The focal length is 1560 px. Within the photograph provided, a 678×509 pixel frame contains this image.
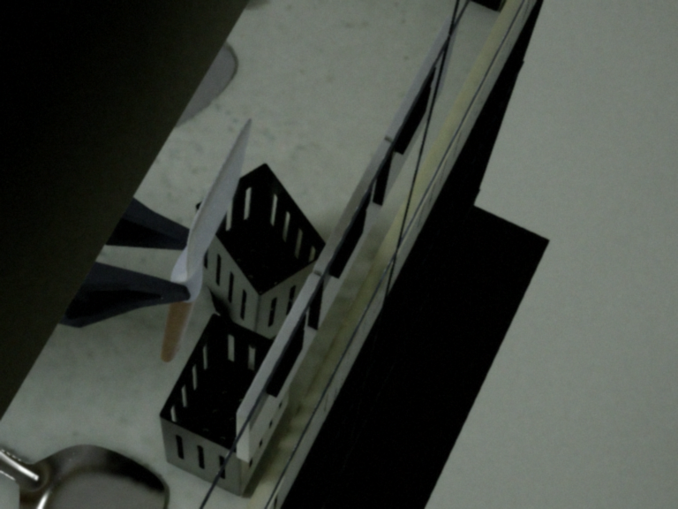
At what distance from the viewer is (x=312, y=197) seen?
4.052 feet

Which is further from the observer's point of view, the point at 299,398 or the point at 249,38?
the point at 249,38

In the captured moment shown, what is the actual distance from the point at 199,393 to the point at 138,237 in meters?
0.26

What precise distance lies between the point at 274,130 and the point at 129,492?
317 millimetres

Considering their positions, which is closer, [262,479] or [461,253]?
[262,479]

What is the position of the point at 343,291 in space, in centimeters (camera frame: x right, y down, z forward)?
(0.4, 2.8, 120.7)

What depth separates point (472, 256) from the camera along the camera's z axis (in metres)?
2.07

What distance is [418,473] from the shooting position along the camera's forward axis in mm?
1952

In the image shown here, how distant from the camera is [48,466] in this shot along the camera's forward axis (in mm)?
1113

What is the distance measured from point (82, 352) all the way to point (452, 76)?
0.38 meters

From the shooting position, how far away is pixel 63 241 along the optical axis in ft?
1.15

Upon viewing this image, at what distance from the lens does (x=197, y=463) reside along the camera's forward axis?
109.9cm

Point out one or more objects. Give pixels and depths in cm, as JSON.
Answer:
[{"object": "white spatula", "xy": [184, 313], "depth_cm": 93.2}]

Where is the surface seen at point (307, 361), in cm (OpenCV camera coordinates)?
(-2.4, 8.1, 118.3)

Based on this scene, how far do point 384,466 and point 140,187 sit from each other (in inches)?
32.21

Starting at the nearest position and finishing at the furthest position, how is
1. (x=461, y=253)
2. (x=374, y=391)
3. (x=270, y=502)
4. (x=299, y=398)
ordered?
(x=270, y=502), (x=299, y=398), (x=374, y=391), (x=461, y=253)

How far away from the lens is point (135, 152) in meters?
0.37

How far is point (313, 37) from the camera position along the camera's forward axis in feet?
4.23
